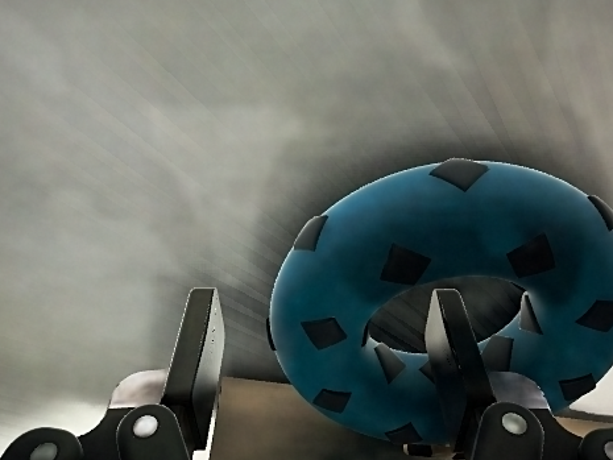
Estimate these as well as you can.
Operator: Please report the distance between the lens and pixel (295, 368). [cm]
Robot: 13.6 centimeters.
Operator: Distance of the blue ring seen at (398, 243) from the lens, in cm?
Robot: 11.0 centimeters.
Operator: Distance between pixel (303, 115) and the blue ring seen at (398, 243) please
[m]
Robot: 0.038 meters.
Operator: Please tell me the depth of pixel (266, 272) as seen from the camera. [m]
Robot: 0.152 meters.
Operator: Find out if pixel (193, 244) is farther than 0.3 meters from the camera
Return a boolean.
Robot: False
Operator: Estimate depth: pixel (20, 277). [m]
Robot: 0.153 meters.
